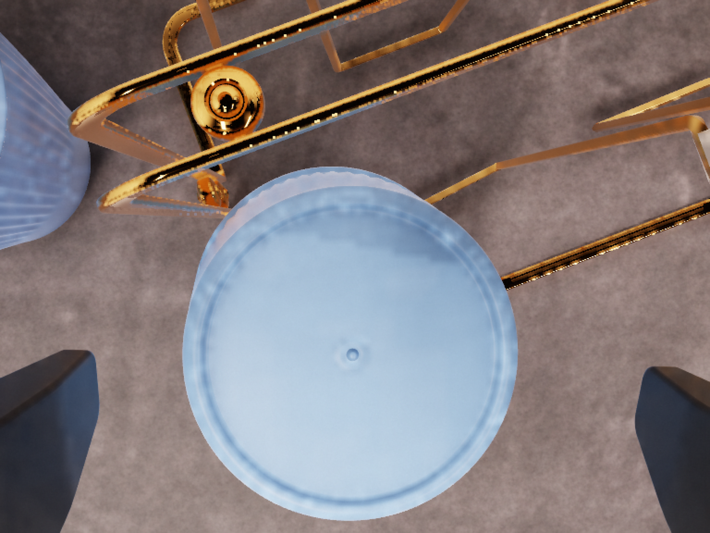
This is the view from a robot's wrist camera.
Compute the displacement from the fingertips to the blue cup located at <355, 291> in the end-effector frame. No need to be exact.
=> 0 in left, 0 in up, 1 in forward
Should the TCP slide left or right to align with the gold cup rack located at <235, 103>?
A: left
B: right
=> A
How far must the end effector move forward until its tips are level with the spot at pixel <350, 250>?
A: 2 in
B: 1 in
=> B
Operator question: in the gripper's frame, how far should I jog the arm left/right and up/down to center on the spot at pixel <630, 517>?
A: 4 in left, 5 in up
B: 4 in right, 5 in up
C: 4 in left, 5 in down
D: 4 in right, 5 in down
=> D
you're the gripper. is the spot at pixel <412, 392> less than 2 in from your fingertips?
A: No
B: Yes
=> B
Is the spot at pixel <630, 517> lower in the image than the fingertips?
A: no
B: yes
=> B
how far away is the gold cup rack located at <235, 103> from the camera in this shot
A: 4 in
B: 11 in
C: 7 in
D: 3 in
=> A
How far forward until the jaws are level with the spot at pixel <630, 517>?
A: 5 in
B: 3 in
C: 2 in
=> A
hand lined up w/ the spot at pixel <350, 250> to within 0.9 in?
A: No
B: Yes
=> B
